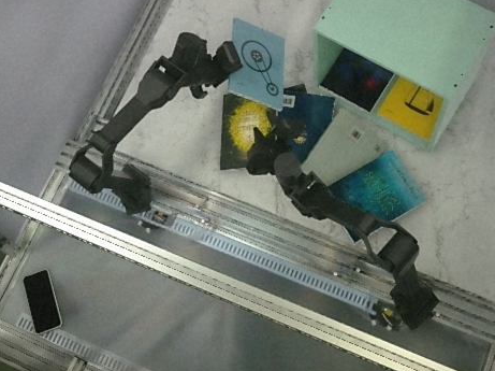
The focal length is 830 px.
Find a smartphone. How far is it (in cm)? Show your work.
Pixel: (39, 312)
Endpoints: (34, 272), (49, 332)
Span in pixels = √((49 - 34)² + (332 - 272)²) = 62 px
True span ≈ 15.6 cm
Depth = focal length × true span / span in pixels = 830 × 15.6 / 62 = 208.8 cm
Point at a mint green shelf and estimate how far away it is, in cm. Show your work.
Pixel: (433, 40)
Endpoints: (326, 9), (470, 87)
Span in pixels = √((470 - 326)² + (87 - 9)²) = 164 px
True span ≈ 40.3 cm
Depth = focal length × true span / span in pixels = 830 × 40.3 / 164 = 204.0 cm
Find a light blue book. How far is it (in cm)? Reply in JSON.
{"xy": [268, 46], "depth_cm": 208.8}
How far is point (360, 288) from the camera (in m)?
2.017
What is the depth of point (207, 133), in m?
2.215
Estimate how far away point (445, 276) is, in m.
2.008
